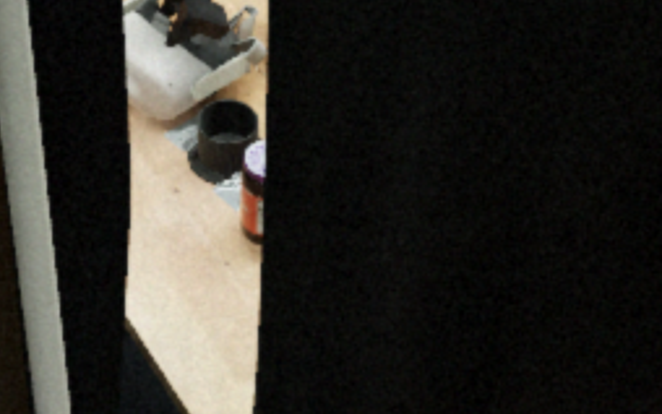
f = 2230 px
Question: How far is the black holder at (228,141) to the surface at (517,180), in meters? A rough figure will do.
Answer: About 0.9 metres.

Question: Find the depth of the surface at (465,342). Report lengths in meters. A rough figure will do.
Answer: About 2.2 metres.

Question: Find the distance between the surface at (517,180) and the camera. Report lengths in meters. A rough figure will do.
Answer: About 2.0 metres.

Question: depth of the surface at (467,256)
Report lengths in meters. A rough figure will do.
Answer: About 2.1 metres.

